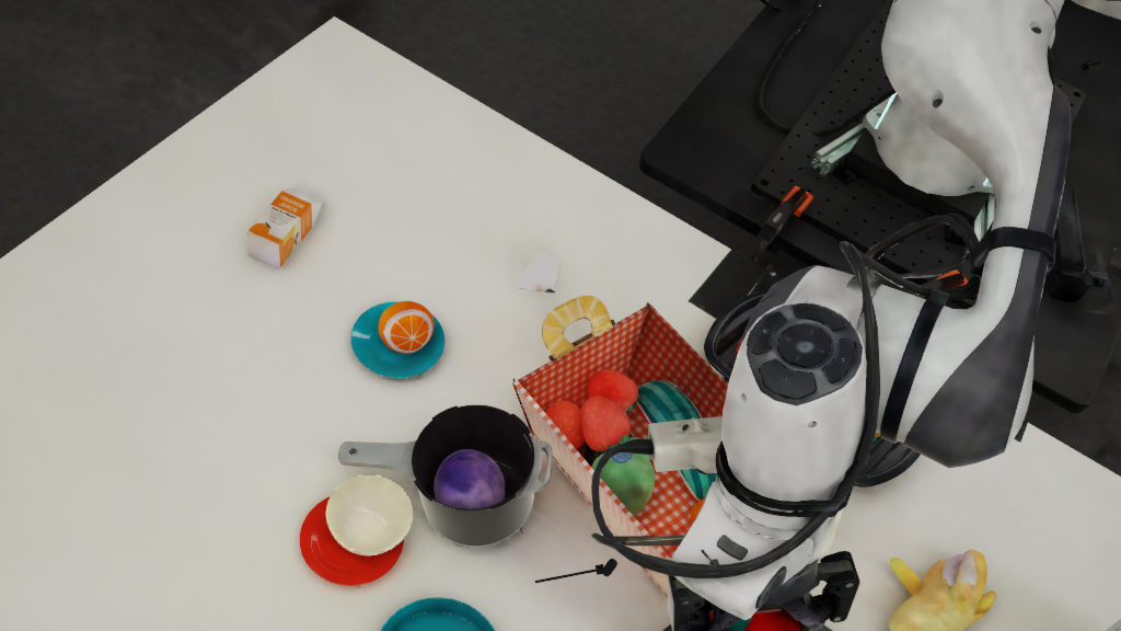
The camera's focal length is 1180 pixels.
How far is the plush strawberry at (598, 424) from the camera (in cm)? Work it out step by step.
True size ≈ 4.5 cm
Opposite edges: (583, 432), (623, 412)
Apparent size = √((623 − 583)² + (432 − 412)²) = 45 px
Depth = focal length × true size ÷ apparent size = 1180 × 4.5 ÷ 45 = 118.0 cm
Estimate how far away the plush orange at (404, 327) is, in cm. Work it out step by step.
True size ≈ 5.7 cm
Opposite edges: (378, 327), (433, 327)
Apparent size = 433 − 378 = 55 px
Depth = focal length × true size ÷ apparent size = 1180 × 5.7 ÷ 55 = 122.3 cm
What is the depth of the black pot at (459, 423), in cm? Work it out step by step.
True size ≈ 11.0 cm
Opposite edges: (421, 499), (487, 405)
Apparent size = √((487 − 421)² + (499 − 405)²) = 115 px
Depth = focal length × true size ÷ apparent size = 1180 × 11.0 ÷ 115 = 112.9 cm
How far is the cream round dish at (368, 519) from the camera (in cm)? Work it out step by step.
True size ≈ 7.9 cm
Opposite edges: (326, 514), (412, 514)
Apparent size = 412 − 326 = 86 px
Depth = focal length × true size ÷ apparent size = 1180 × 7.9 ÷ 86 = 108.4 cm
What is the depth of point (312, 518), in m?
1.12
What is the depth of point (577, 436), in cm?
118.0
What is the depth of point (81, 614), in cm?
103.6
